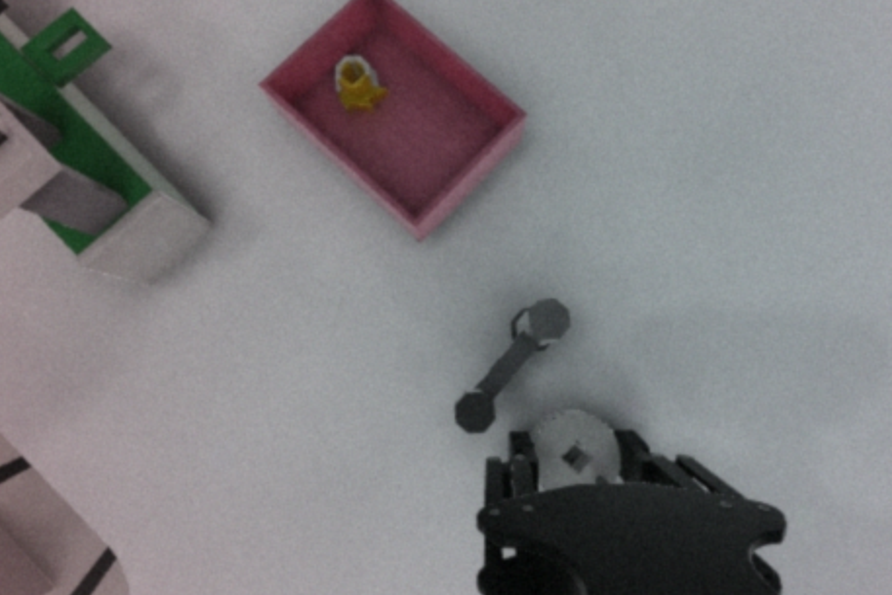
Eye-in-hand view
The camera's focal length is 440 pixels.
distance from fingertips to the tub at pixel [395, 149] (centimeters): 17
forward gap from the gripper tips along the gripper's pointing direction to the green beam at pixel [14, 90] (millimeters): 6
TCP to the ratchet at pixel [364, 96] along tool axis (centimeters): 4
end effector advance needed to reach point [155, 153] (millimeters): 44
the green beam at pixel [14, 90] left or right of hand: left
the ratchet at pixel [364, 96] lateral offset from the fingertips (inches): left 4
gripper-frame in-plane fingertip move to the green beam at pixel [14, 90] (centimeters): left 24, up 16
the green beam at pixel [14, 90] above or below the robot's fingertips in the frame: above
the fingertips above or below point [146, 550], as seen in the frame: above
